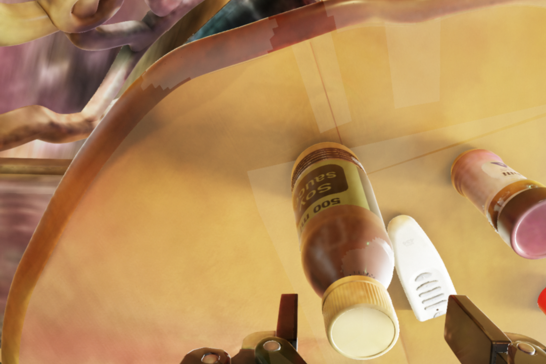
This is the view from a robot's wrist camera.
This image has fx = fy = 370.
How much more forward travel do the fingers need to be level with the dark sauce bottle at (351, 241)?
=> 1.3 inches
How much more forward travel do the fingers need to be level with the white remote control?
=> 7.7 inches
How much more forward travel do the fingers need to be level with the point at (312, 251)?
=> 1.7 inches
How much more forward travel do the fingers need to be level with the point at (503, 187)?
=> 4.6 inches
How much more forward travel do the fingers need to be level with the point at (489, 185)?
=> 5.3 inches
Say whether the arm needs to shift left or right to align with the white remote control.
=> right
From the wrist camera's point of view, how high or low is the dark sauce bottle at (351, 241) relative to the gripper's aim?
=> 0.9 inches up
